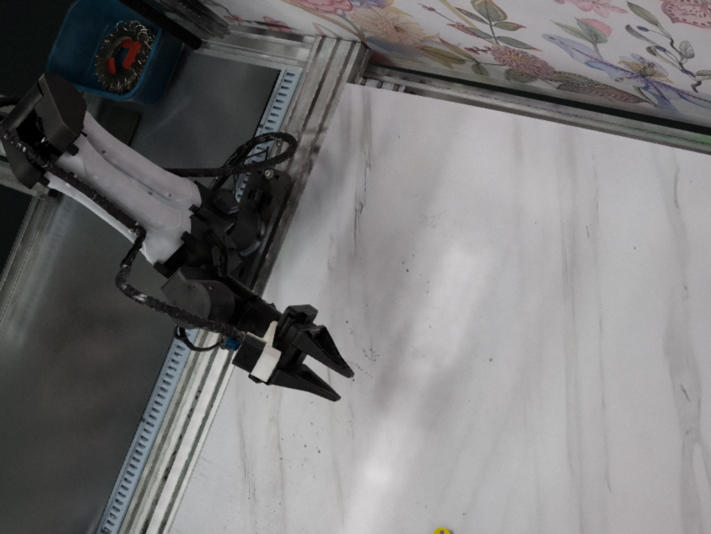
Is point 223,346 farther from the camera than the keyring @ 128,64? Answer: no
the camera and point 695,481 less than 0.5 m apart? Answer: no
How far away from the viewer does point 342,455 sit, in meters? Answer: I'd estimate 1.45 m.
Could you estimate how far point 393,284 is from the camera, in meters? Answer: It's about 1.48 m away.
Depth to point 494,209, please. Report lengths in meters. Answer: Looks like 1.43 m.
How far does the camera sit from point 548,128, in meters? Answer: 1.41 m, roughly.
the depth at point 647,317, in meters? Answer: About 1.28 m.
